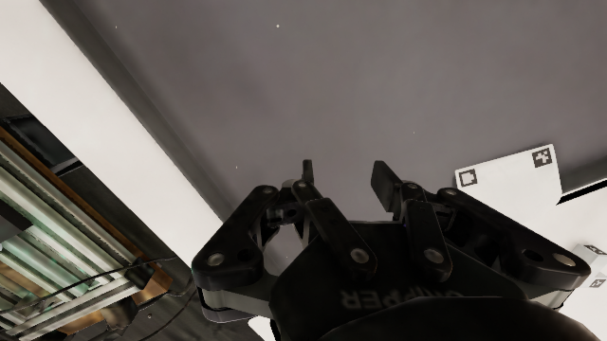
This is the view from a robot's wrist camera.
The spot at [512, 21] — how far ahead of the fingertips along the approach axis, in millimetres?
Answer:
Close to 100 mm.
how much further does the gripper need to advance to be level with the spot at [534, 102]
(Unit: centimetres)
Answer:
Looks like 10.1 cm.
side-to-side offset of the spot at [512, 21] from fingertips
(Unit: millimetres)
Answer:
Roughly 177 mm to the right.
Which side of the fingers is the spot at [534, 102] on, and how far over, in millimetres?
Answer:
Maybe 235 mm to the right.
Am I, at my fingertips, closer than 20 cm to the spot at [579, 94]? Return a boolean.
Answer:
false
